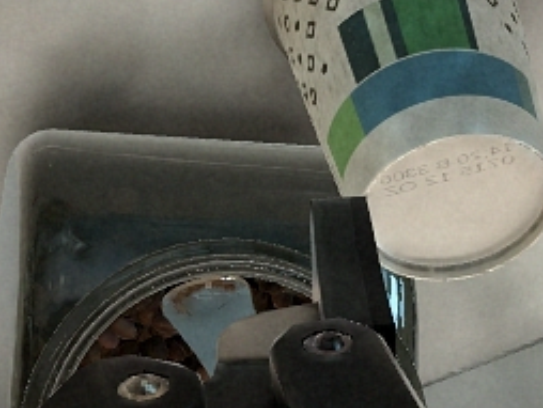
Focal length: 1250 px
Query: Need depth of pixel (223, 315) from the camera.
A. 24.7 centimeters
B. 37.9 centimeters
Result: B. 37.9 centimeters
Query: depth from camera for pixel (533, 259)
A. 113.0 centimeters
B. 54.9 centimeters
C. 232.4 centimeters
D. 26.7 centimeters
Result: B. 54.9 centimeters
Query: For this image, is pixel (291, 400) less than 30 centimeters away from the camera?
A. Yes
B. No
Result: A. Yes
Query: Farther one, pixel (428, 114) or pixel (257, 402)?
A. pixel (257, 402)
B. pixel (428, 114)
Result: B. pixel (428, 114)
